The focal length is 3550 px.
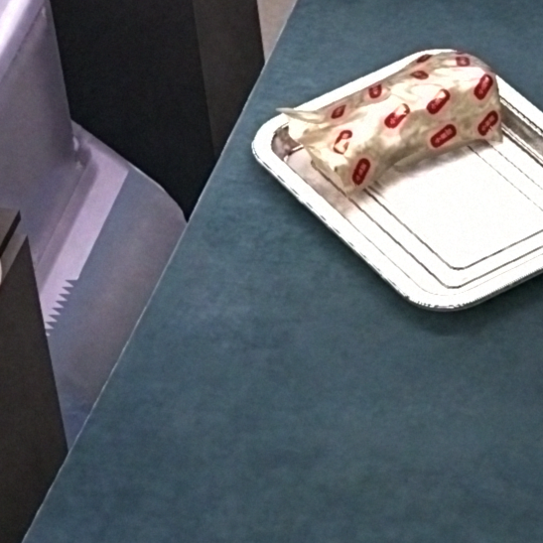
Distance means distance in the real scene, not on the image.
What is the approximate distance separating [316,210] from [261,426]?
0.635 ft

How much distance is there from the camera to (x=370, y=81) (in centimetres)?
248.4

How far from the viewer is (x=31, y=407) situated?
2.471m

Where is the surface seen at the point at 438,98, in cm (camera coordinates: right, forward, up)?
(11.4, 241.6, 11.8)

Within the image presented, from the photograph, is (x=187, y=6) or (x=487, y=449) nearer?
(x=487, y=449)

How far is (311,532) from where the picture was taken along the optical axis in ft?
7.119

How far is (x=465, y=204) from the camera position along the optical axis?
94.30 inches

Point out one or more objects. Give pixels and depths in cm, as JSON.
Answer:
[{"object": "wrapped bread loaf", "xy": [347, 135], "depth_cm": 240.2}, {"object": "silver metal tray", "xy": [534, 192], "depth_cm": 239.9}]

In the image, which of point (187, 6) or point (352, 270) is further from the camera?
point (187, 6)

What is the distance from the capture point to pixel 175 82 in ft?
9.133

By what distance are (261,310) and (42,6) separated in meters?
0.388

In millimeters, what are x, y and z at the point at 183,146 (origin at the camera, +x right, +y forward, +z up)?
(-70, 2824, 100)

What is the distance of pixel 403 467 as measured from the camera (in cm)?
220.6

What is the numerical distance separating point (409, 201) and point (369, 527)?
12.39 inches

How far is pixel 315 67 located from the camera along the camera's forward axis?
253.8 centimetres

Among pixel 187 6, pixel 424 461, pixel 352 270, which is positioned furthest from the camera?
pixel 187 6

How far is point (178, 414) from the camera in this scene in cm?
226.6

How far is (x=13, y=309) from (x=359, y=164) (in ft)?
0.839
